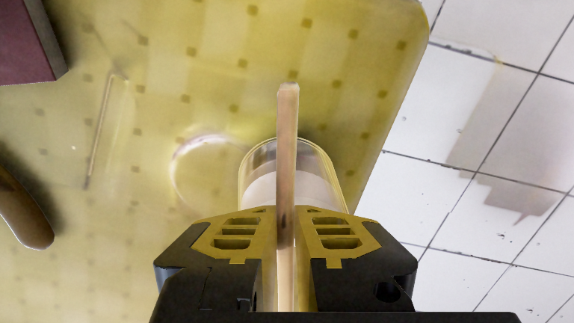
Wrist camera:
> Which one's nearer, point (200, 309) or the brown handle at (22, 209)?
I'd say point (200, 309).
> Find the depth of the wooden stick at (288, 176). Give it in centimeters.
Somewhere near 14.0 centimeters.
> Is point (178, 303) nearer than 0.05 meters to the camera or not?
No.
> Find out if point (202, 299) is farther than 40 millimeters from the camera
Yes.
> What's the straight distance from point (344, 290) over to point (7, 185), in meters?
approx 0.192 meters
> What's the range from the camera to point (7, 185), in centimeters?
Roughly 20.2 centimeters.
